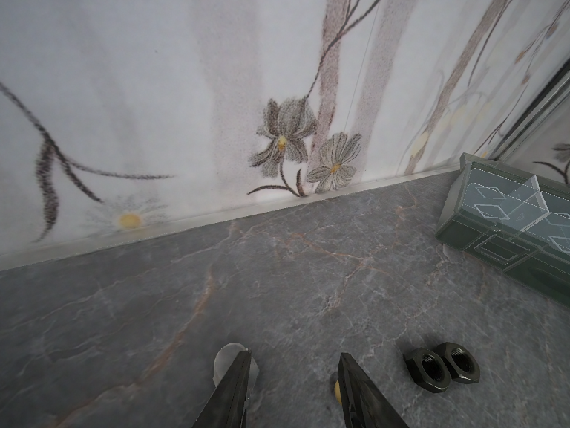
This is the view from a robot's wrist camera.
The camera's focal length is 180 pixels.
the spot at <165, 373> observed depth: 11.5 cm
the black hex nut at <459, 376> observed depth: 12.2 cm
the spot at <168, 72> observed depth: 15.3 cm
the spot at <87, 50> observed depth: 12.8 cm
